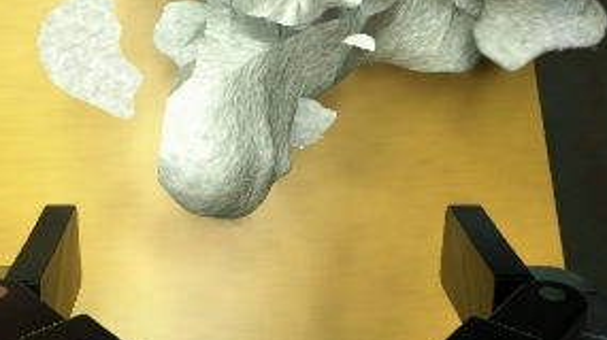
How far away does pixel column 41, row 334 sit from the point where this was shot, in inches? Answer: 4.6
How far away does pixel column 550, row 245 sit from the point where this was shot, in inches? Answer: 13.5
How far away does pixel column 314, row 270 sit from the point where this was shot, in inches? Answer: 12.9
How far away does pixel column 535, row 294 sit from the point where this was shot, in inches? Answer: 5.7
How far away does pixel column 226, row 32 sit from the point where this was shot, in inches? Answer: 9.1
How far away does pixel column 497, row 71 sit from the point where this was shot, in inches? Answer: 13.9
